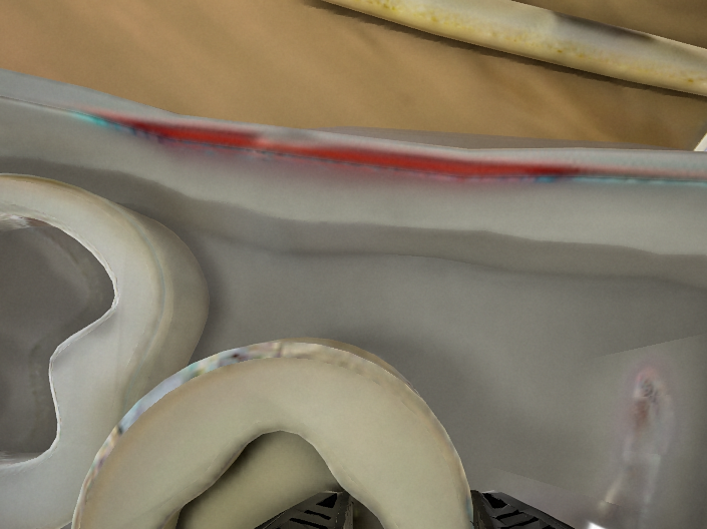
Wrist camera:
Prompt: the 3d offset from hand to the cream stick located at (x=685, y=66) in hand frame
Use a full sentence.
Response: In the tool frame, the cream stick is offset from the fingertips by 85 millimetres right, 73 millimetres up and 109 millimetres forward.

